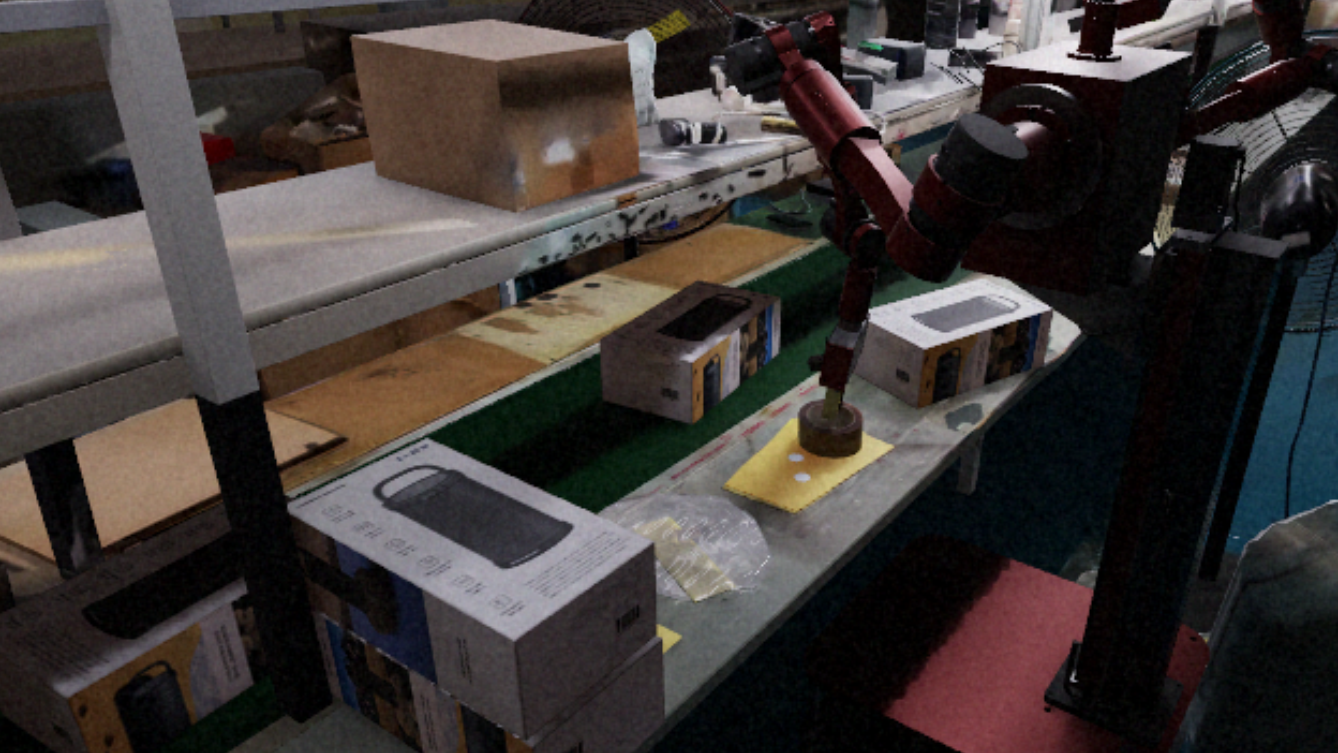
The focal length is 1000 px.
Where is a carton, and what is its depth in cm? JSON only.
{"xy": [517, 114], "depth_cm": 123.4}
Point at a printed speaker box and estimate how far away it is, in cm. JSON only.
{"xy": [417, 535], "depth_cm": 101.8}
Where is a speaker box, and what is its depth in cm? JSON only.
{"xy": [955, 344], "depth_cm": 181.9}
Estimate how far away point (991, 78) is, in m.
1.268
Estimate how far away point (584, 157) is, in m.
1.347
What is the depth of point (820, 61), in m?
1.339
